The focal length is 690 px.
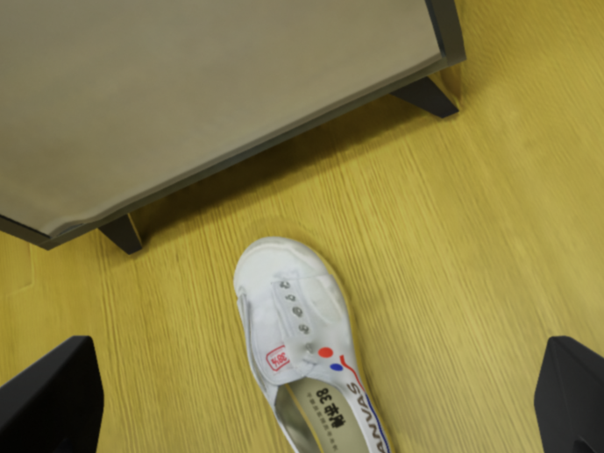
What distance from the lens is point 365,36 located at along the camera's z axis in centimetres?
47.3

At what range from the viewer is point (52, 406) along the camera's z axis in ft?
0.279

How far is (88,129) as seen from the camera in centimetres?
47.7

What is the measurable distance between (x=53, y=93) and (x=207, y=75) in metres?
0.099

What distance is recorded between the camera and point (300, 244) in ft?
2.093

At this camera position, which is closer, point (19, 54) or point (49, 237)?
point (19, 54)

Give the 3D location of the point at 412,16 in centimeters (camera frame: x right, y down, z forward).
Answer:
(7.6, -14.4, 46.8)

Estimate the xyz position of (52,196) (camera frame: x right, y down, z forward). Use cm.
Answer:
(-19.6, -2.3, 53.8)

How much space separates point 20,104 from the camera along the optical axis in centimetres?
43.4

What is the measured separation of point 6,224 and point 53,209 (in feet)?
0.132

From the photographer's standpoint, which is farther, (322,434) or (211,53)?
(322,434)

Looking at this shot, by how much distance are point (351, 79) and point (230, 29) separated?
120mm

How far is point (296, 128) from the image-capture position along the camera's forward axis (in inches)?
21.95

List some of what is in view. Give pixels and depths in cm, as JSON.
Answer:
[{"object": "white canvas shoe", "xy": [309, 333], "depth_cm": 56.8}]

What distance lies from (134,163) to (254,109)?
0.104m

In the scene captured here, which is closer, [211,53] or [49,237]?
[211,53]

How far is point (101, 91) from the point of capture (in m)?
0.445

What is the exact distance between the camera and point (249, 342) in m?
0.571
